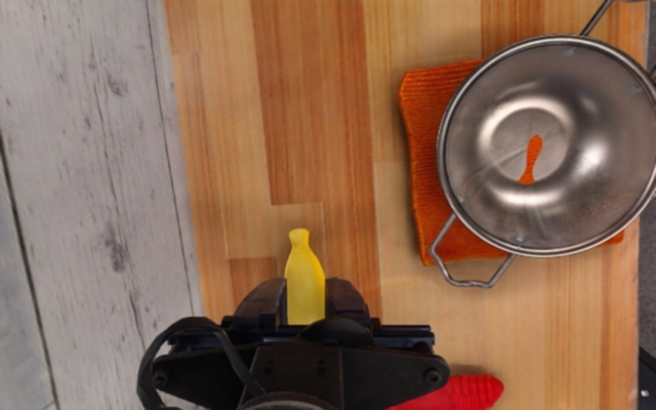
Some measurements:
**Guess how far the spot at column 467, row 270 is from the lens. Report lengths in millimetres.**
240 mm.

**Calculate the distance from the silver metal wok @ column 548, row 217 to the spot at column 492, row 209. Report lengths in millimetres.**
28 mm.

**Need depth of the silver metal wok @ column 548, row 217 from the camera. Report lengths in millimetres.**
211 mm.

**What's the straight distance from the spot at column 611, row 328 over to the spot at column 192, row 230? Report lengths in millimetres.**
246 mm.

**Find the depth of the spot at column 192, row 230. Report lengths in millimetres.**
255 mm.

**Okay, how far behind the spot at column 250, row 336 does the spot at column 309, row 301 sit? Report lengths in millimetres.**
53 mm.

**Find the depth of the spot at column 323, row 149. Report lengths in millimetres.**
238 mm.

